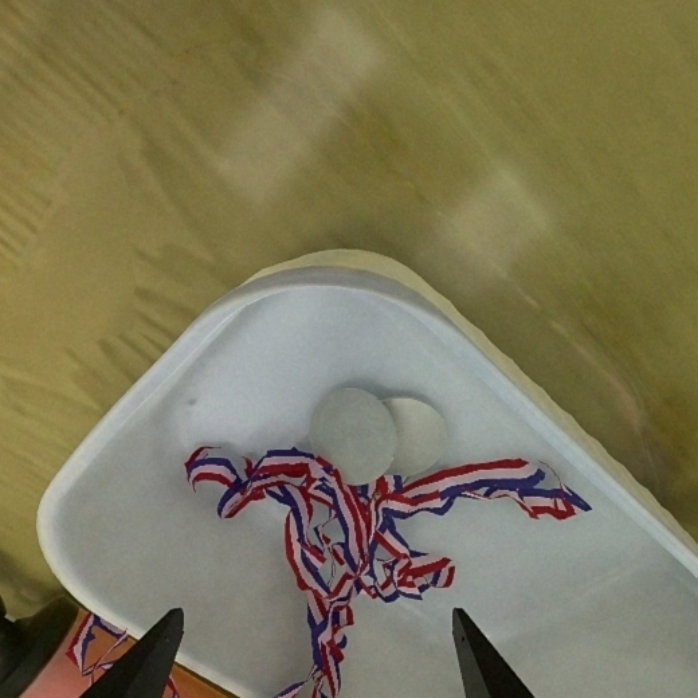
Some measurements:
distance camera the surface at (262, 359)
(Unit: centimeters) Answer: Approximately 19.2cm.
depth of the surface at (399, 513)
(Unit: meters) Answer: I'd say 0.195m.
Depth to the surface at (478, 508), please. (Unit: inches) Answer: It's roughly 8.6in from the lens.
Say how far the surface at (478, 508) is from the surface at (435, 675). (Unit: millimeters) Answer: About 99mm.
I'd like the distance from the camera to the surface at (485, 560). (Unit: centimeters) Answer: Approximately 23.4cm.
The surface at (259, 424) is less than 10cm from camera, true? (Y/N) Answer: N
